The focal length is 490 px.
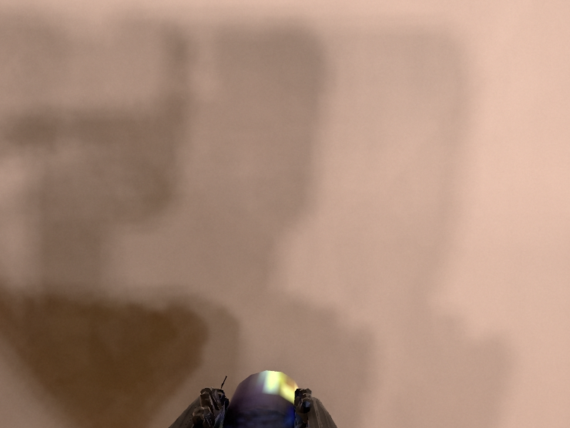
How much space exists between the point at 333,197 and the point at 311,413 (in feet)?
0.187

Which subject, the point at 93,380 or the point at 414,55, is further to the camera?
the point at 93,380

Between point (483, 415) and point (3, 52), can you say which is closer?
point (3, 52)

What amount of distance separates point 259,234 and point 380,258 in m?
0.033

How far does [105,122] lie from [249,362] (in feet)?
0.250

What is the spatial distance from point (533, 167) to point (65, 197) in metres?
0.118

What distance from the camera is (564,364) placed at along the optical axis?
0.143 meters

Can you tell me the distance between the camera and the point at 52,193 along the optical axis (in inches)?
4.95

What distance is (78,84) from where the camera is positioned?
0.117 metres

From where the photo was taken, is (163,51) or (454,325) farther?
(454,325)

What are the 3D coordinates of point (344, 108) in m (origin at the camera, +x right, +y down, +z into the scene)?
(0.014, -0.025, 0.119)

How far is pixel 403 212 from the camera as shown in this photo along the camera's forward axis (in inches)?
5.02

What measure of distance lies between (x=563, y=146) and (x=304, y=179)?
6.4 centimetres

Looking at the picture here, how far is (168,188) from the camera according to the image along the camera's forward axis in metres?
0.125

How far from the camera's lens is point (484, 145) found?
0.122m

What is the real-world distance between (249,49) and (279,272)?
0.188 ft

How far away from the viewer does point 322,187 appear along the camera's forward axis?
0.125 meters

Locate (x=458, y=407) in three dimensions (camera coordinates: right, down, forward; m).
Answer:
(0.052, 0.058, 0.148)

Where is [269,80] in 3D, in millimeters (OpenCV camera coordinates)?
(-4, -31, 117)

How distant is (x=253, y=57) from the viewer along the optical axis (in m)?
0.115

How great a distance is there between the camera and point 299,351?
141 millimetres
